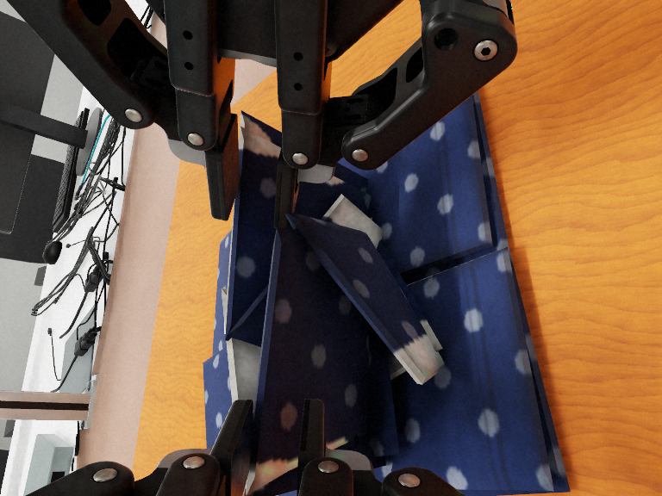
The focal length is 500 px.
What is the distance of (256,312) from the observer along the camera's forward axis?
19.8cm

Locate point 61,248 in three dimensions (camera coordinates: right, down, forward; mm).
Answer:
(-741, 1, 1377)

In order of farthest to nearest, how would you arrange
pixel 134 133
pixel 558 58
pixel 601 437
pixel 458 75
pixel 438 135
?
pixel 134 133
pixel 438 135
pixel 558 58
pixel 601 437
pixel 458 75

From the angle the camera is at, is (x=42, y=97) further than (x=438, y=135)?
Yes

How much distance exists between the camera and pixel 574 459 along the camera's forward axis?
0.514ft

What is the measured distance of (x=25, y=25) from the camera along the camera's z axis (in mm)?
1371

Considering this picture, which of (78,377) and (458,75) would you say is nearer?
(458,75)

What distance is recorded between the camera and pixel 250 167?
0.689ft

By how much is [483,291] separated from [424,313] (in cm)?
2.9

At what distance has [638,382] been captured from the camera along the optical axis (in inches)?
5.81

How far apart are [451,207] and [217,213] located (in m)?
0.094

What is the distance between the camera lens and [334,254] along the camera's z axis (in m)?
0.188

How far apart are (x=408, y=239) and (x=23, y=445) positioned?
132.6cm

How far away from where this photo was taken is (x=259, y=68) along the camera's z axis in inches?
23.28

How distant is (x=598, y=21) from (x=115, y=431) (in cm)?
73.7

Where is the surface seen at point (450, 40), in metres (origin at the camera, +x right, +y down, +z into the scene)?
(0.029, -0.051, 0.123)

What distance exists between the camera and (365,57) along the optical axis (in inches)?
11.66

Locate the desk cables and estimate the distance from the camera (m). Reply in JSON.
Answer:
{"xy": [88, 339], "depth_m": 0.893}
